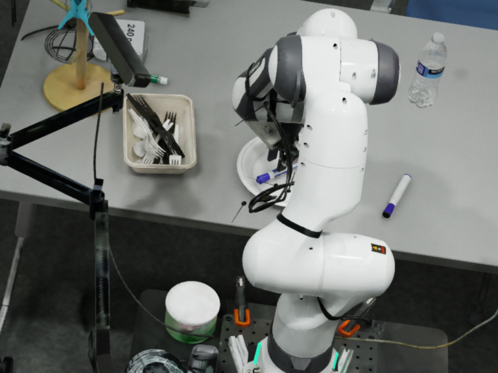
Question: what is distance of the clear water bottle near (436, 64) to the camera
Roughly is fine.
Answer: about 3.1 metres

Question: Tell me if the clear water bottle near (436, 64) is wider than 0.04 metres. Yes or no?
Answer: yes

